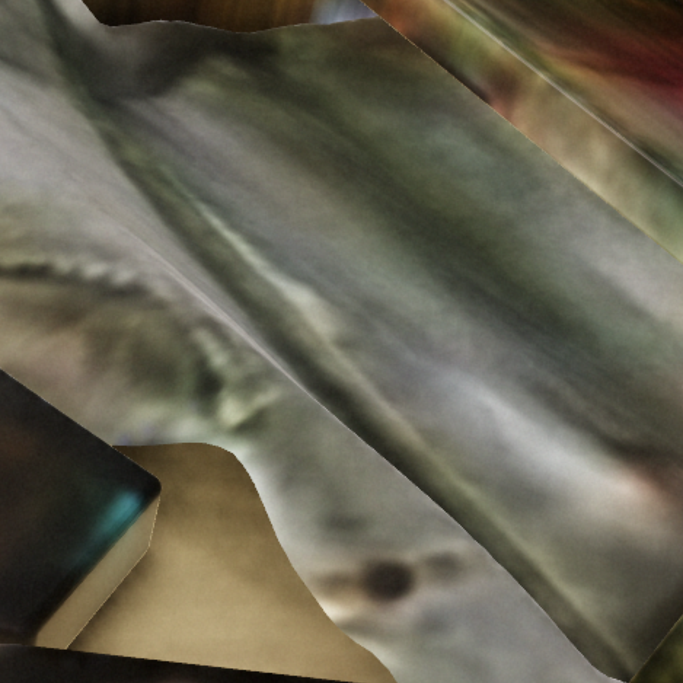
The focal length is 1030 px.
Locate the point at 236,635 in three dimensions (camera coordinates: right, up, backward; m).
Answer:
(-0.020, -0.056, -0.195)

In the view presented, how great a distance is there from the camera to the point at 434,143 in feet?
1.224

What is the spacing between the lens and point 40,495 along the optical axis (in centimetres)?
18.4

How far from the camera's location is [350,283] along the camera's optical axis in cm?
29.7

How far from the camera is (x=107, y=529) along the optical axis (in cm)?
18.2

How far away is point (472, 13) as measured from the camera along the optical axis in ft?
0.698

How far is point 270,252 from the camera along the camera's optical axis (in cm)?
29.8

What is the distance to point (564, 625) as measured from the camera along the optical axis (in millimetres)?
215

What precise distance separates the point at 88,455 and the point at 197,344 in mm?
34

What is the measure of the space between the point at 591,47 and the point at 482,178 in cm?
14.0

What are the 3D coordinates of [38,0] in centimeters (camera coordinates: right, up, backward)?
(-8.7, 9.8, -33.5)

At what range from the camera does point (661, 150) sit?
18.8cm

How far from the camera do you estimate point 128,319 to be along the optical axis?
0.225m

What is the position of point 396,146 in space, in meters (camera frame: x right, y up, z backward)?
(0.020, 0.066, -0.370)
